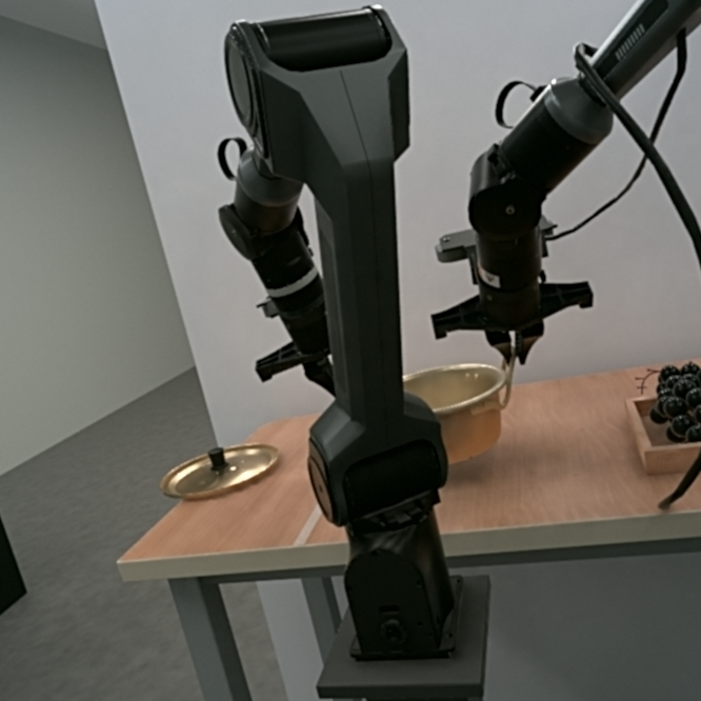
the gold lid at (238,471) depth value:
88.9 centimetres
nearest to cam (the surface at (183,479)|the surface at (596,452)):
the surface at (596,452)
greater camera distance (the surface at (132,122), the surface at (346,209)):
the surface at (132,122)
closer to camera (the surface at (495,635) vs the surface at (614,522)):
the surface at (614,522)
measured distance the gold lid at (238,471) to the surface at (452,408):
36.9 centimetres
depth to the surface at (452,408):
64.4 centimetres
